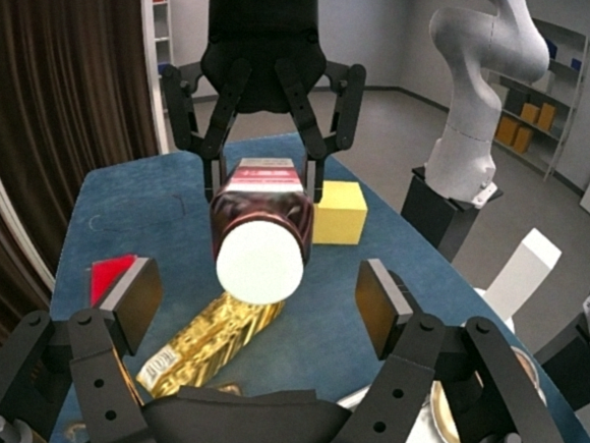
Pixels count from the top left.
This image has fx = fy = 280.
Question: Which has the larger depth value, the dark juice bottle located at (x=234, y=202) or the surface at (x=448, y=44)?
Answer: The surface at (x=448, y=44).

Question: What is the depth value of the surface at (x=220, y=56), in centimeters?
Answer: 15.0 centimeters.

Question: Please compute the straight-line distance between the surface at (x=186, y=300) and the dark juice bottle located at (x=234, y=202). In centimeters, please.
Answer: 24.3 centimeters.

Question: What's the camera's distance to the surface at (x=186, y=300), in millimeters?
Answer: 323 millimeters.

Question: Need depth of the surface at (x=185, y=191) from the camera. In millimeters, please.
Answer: 499 millimeters.

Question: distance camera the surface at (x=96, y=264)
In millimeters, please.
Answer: 325 millimeters.

